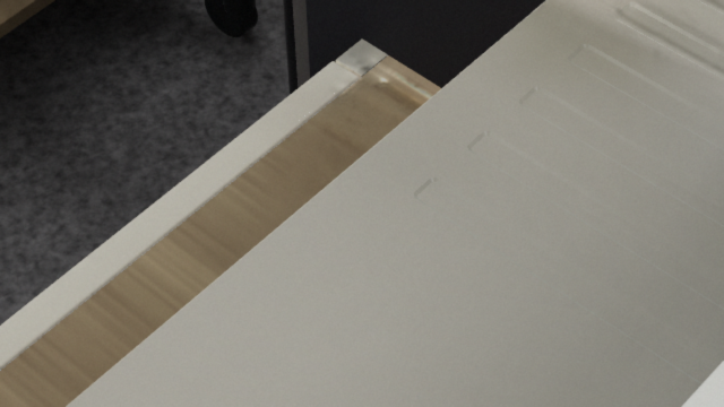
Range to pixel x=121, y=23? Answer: 1.27 m
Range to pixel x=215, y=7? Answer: 1.25 m
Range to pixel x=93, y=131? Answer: 1.20 m
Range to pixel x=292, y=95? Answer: 0.56 m
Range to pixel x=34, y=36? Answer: 1.27 m
